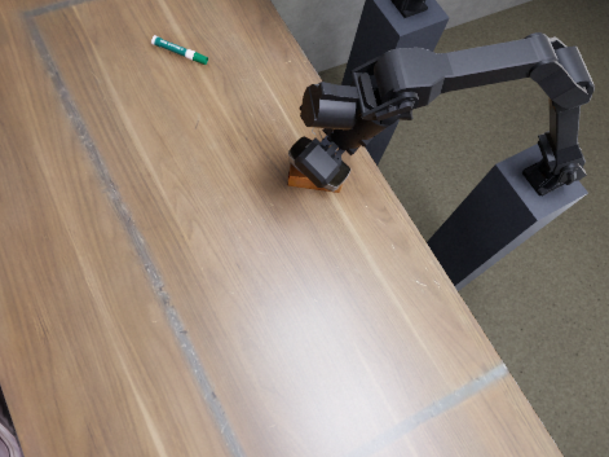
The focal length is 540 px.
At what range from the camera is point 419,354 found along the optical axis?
921 millimetres

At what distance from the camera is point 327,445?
846 millimetres

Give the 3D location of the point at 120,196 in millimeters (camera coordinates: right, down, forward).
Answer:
(-329, -58, 969)

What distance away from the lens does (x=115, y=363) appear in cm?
85.7

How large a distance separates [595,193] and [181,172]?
1.802 meters

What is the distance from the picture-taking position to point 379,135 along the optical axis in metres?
1.636

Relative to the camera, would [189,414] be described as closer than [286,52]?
Yes

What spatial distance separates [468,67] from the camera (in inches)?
27.03

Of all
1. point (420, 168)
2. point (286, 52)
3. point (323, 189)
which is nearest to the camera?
point (323, 189)

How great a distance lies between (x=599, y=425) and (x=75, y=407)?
167.9 centimetres

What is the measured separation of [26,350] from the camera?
2.785 ft

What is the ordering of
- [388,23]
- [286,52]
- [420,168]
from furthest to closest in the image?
[420,168], [388,23], [286,52]

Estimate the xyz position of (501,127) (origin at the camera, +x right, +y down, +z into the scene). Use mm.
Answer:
(811, -416, 2223)

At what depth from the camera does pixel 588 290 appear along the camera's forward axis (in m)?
1.977

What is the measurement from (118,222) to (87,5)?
0.503 meters

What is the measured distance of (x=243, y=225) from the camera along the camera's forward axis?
97.5 cm

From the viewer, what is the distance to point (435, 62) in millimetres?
689

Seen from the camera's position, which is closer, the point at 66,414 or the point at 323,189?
the point at 66,414

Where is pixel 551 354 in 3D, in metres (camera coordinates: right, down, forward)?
(0.853, 0.433, 1.864)

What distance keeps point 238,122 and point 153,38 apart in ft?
0.826

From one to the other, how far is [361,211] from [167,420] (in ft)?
1.607

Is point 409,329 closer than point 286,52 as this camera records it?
Yes

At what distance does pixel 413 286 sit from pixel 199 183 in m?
0.432
